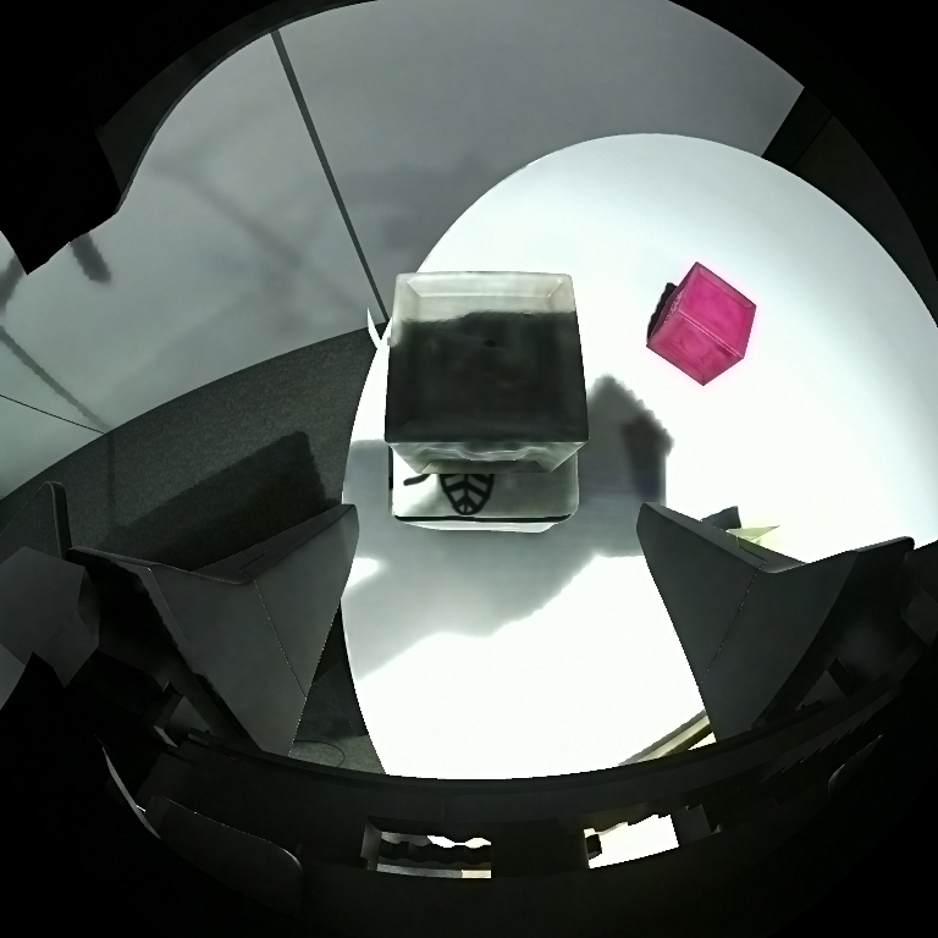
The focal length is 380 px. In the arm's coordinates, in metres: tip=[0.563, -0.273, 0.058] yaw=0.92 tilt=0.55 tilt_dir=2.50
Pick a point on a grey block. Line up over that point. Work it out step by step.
Grey block: at (485, 354)
Spot straight below the gripper: (492, 525)
Offset right in the picture ≈ -0.005 m
Offset up in the picture ≈ 0.045 m
Picture right, in the arm's axes = (cos(yaw), sin(yaw)) = (cos(0.92), sin(0.92)) = (0.606, 0.796)
Picture up, in the arm's axes = (-sin(yaw), cos(yaw)) = (-0.796, 0.606)
Move = offset right × picture right + offset up × picture up = -0.005 × (0.606, 0.796) + 0.045 × (-0.796, 0.606) = (-0.039, 0.023) m
Goal = tip + move = (0.563, -0.273) + (-0.039, 0.023) = (0.524, -0.250) m
Length of the move = √((-0.039)² + 0.023²) = 0.045 m
Lined up already (within 0.02 m)? 0.045 ≥ 0.02, so no
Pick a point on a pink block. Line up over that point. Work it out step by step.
Pink block: at (715, 332)
Spot straight below the gripper: (492, 525)
Offset right in the picture ≈ 0.138 m
Offset up in the picture ≈ 0.110 m
Picture right, in the arm's axes = (cos(yaw), sin(yaw)) = (cos(0.92), sin(0.92)) = (0.606, 0.796)
Picture up, in the arm's axes = (-sin(yaw), cos(yaw)) = (-0.796, 0.606)
Move = offset right × picture right + offset up × picture up = 0.138 × (0.606, 0.796) + 0.110 × (-0.796, 0.606) = (-0.004, 0.177) m
Goal = tip + move = (0.563, -0.273) + (-0.004, 0.177) = (0.559, -0.096) m
Length of the move = √((-0.004)² + 0.177²) = 0.177 m
Lined up already (within 0.02 m)? 0.177 ≥ 0.02, so no
